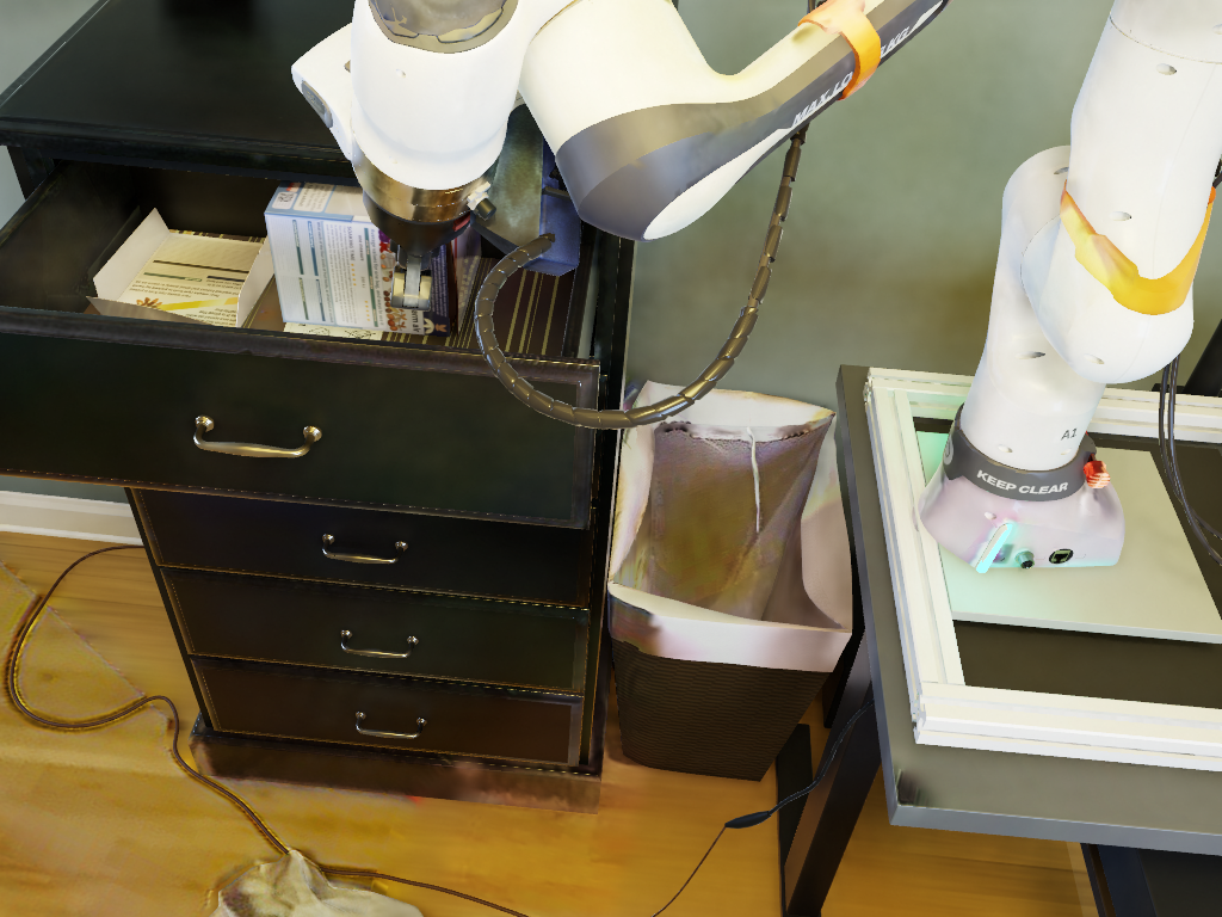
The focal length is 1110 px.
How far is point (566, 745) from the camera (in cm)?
175.6
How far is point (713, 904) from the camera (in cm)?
178.0
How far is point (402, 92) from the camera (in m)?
0.540
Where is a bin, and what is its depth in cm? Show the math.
Location: (772, 576)
Endpoints: (729, 390), (729, 778)
Size in the image = 778 - 390 = 388 px
Physical size ≈ 66.2 cm
Depth = focal length × physical size / size in the image = 1110 × 66.2 / 388 = 189.4 cm
